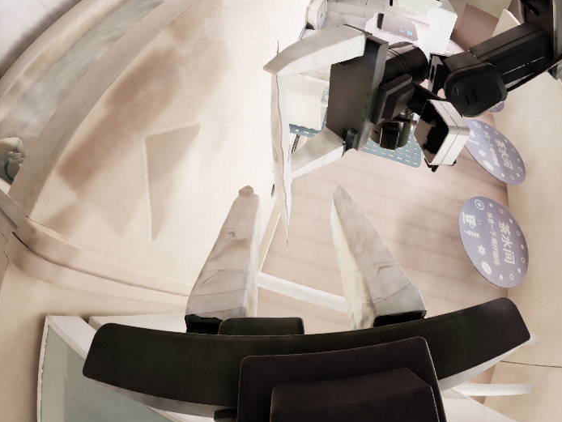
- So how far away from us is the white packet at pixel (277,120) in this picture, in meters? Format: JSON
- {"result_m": 0.114}
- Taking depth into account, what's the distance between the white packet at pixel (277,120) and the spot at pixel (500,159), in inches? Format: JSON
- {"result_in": 39.5}
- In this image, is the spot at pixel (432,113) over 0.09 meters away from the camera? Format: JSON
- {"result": true}
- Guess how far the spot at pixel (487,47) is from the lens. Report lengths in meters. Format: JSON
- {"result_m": 0.167}
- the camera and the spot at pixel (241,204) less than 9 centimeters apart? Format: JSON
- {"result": false}
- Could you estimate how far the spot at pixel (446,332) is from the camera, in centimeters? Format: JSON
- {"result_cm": 4.8}
